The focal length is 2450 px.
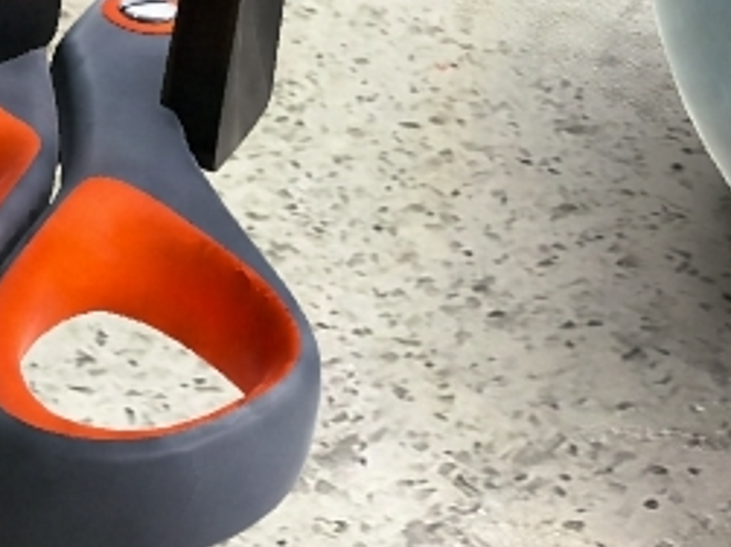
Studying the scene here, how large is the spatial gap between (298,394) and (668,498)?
8.36 inches

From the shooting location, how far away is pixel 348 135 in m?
0.539

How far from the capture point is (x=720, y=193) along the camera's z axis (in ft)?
1.794

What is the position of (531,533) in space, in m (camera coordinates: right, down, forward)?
(0.029, 0.046, 0.432)

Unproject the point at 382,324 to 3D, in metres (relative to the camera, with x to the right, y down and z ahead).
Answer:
(0.003, 0.010, 0.479)

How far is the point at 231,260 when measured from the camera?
0.871 ft

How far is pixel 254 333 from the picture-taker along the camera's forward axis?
0.854 feet

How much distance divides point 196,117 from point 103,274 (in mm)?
33

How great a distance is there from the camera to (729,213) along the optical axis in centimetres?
54.0

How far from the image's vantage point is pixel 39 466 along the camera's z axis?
23.2 centimetres

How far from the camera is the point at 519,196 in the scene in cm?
53.0

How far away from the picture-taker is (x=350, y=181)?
1.713 ft

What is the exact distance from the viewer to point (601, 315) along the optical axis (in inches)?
19.52

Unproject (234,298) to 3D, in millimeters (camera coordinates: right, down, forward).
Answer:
(-14, 3, 264)
